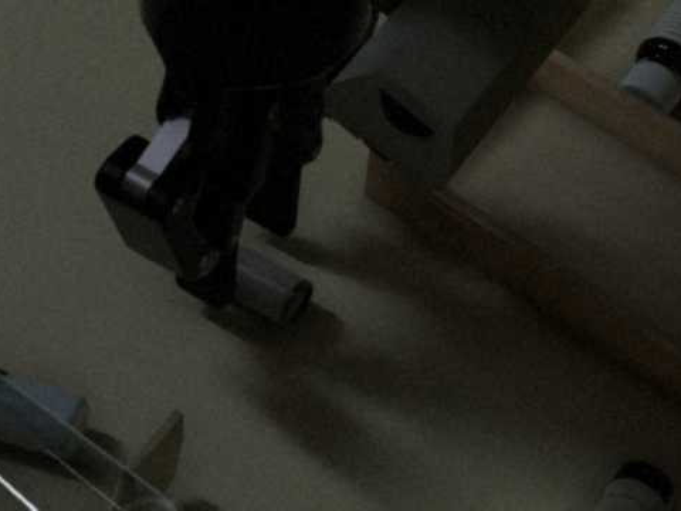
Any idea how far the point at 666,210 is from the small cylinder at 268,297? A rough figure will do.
6 inches
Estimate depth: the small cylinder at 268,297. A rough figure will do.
35 inches
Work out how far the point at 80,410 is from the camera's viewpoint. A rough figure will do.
34 inches
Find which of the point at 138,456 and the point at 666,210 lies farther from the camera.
the point at 666,210
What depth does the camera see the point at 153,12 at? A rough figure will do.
31 inches
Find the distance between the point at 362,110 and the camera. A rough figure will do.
28 inches
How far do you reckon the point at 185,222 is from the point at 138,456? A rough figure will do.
3 inches
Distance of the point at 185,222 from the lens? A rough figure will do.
32 inches
